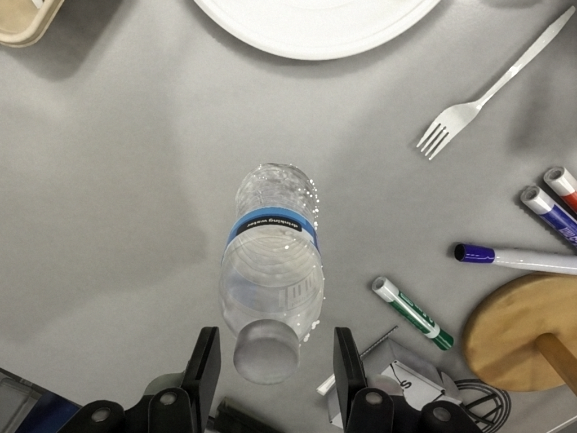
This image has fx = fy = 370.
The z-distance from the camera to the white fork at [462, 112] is 306mm.
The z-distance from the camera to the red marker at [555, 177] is 331mm.
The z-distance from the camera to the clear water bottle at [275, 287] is 179mm.
